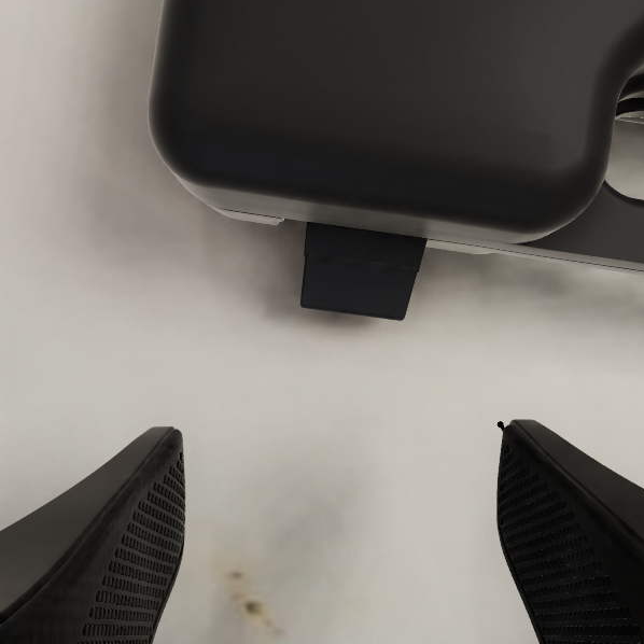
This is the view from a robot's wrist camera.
required lateral move for the point at column 282, row 432:
left
the point at column 336, row 541 forward distance from tips along the gripper's pointing direction (cm):
3
sideways and up-down gripper shift to the point at column 336, row 541 (cm; count right and up as positive):
(0, -4)
the point at column 282, row 432 along-axis offset from the fingertips (cm):
4
horizontal and vertical gripper correction for the point at column 521, row 169 (cm; count right and up as positive):
(3, 5)
